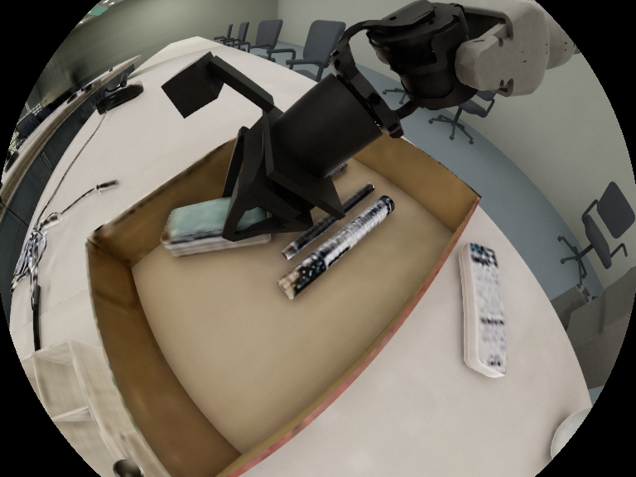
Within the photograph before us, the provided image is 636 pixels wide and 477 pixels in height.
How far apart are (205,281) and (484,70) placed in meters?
0.261

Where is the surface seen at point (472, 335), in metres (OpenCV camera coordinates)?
(0.142, 0.089, 0.156)

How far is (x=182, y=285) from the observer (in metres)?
0.180

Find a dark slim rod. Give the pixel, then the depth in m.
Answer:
(311, 235), 0.210 m

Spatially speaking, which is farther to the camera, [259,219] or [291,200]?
[259,219]

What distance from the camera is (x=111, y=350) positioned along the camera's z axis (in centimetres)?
8.7

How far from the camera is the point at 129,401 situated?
0.233 feet

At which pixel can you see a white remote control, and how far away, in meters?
(490, 321), 0.157 meters

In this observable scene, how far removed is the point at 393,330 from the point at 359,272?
95 mm

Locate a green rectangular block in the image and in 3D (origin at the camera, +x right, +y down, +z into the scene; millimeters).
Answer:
[196,232], at (-107, -5, 176)

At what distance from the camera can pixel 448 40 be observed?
2.68 inches

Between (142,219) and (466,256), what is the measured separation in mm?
337

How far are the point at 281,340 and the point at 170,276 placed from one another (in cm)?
12.6

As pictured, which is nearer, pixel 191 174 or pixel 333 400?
pixel 333 400

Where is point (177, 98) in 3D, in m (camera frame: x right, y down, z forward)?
(-0.072, -0.072, 0.082)

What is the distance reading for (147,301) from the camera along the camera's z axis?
0.165 meters

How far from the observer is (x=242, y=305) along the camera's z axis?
0.579 ft

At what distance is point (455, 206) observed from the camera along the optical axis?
0.728ft

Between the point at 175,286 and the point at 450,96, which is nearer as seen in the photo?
the point at 450,96

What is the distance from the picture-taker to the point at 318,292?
0.190 metres
